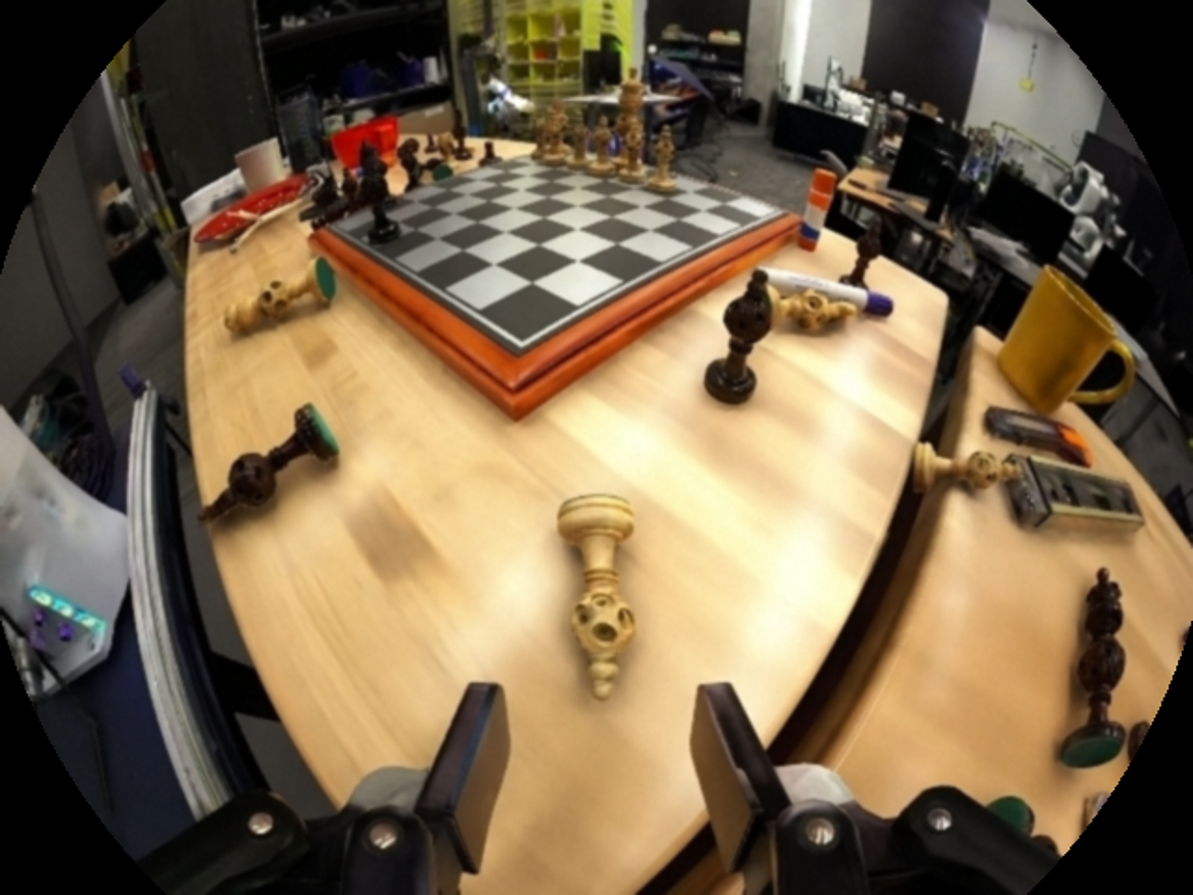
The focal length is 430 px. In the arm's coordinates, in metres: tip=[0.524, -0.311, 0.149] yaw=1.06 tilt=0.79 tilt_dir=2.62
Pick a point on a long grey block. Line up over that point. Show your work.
Long grey block: at (1065, 508)
Going straight down, the gripper lands at: (596, 718)
Gap right in the picture ≈ 0.283 m
Gap up in the picture ≈ 0.055 m
Picture right, in the arm's axes = (cos(yaw), sin(yaw)) = (cos(1.06), sin(1.06)) = (0.489, 0.872)
Picture up, in the arm's axes = (-sin(yaw), cos(yaw)) = (-0.872, 0.489)
Move = gap right · picture right + gap up · picture up = 0.283 · (0.489, 0.872) + 0.055 · (-0.872, 0.489) = (0.090, 0.274) m
Goal = tip + move = (0.524, -0.311) + (0.090, 0.274) = (0.614, -0.037) m
Length of the move = √(0.090² + 0.274²) = 0.288 m
Lined up before moving (within 0.02 m)? 0.288 ≥ 0.02, so no
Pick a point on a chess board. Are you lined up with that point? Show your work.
Chess board: at (506, 284)
Going straight down, the gripper lands at: (596, 718)
Gap right in the picture ≈ -0.056 m
Gap up in the picture ≈ 0.224 m
Picture right, in the arm's axes = (cos(yaw), sin(yaw)) = (cos(1.06), sin(1.06)) = (0.489, 0.872)
Picture up, in the arm's axes = (-sin(yaw), cos(yaw)) = (-0.872, 0.489)
Move = gap right · picture right + gap up · picture up = -0.056 · (0.489, 0.872) + 0.224 · (-0.872, 0.489) = (-0.223, 0.061) m
Goal = tip + move = (0.524, -0.311) + (-0.223, 0.061) = (0.301, -0.250) m
Length of the move = √((-0.223)² + 0.061²) = 0.231 m
Lined up (within 0.02 m)? 0.231 ≥ 0.02, so no
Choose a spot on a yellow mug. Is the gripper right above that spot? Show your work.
Yellow mug: at (1033, 349)
Going straight down, the gripper lands at: (596, 718)
Gap right in the picture ≈ 0.343 m
Gap up in the picture ≈ 0.182 m
Picture right, in the arm's axes = (cos(yaw), sin(yaw)) = (cos(1.06), sin(1.06)) = (0.489, 0.872)
Picture up, in the arm's axes = (-sin(yaw), cos(yaw)) = (-0.872, 0.489)
Move = gap right · picture right + gap up · picture up = 0.343 · (0.489, 0.872) + 0.182 · (-0.872, 0.489) = (0.009, 0.388) m
Goal = tip + move = (0.524, -0.311) + (0.009, 0.388) = (0.533, 0.077) m
Length of the move = √(0.009² + 0.388²) = 0.388 m
Lined up (within 0.02 m)? 0.388 ≥ 0.02, so no
